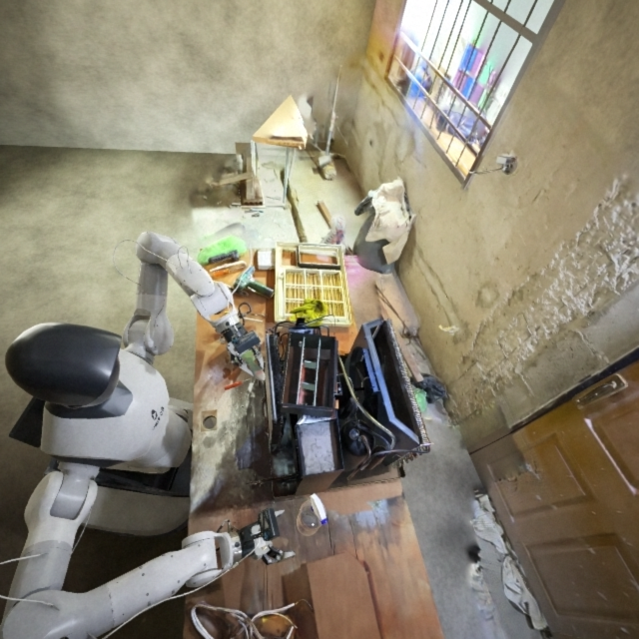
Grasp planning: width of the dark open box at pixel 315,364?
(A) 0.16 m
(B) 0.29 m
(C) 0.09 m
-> (A)
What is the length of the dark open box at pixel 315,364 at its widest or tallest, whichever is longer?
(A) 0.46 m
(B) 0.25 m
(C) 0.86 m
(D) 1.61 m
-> (B)
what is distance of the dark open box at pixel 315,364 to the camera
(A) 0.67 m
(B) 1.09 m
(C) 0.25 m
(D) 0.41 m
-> (B)
